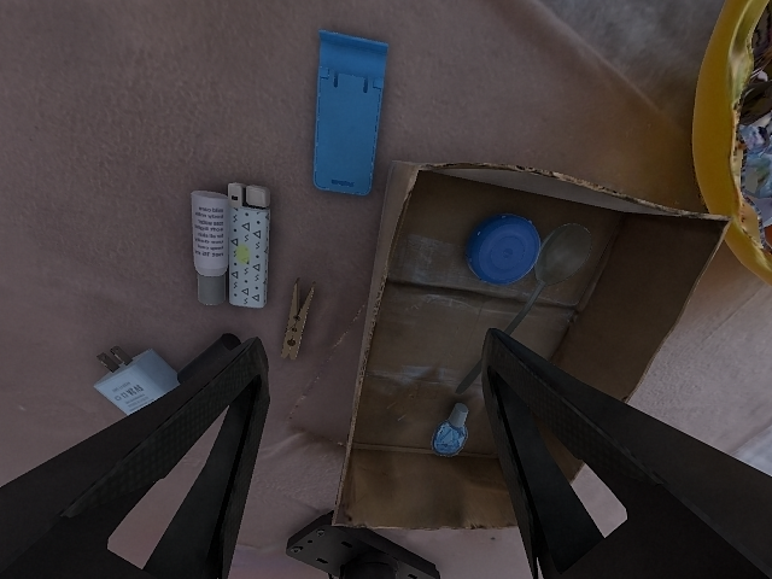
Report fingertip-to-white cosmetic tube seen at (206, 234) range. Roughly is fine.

The distance separating the white cosmetic tube seen at (206, 234) from the fingertips is 14 cm.

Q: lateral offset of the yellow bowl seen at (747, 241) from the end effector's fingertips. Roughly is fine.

The left-right offset of the yellow bowl seen at (747, 241) with respect to the end effector is 21 cm to the right.

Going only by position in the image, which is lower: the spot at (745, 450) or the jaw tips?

In the image, the spot at (745, 450) appears lower than the jaw tips.

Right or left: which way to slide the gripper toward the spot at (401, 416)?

The spot at (401, 416) is positioned to the gripper's right.

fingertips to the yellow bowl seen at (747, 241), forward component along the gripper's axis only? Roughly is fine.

Along where the gripper points, the separation between its tips and the yellow bowl seen at (747, 241) is 7 cm.

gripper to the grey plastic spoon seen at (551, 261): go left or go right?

The grey plastic spoon seen at (551, 261) lies to the gripper's right.

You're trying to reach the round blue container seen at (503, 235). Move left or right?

In the photo, the round blue container seen at (503, 235) is found to the right of the gripper.

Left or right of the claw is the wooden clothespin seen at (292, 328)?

The side of the gripper that the wooden clothespin seen at (292, 328) is on is the left.

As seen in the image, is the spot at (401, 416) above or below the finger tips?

The spot at (401, 416) appears below the finger tips in the image.

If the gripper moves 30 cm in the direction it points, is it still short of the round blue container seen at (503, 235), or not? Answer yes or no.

No

